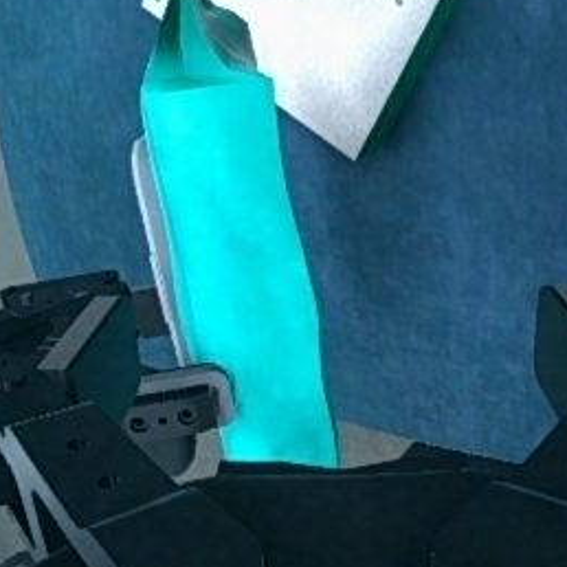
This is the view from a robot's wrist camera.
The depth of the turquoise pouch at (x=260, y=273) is 212 millimetres.
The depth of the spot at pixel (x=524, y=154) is 349 millimetres.
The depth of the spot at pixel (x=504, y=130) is 351 millimetres.
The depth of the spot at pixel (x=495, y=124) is 352 millimetres.
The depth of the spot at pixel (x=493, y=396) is 422 millimetres.
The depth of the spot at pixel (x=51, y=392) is 102 millimetres.
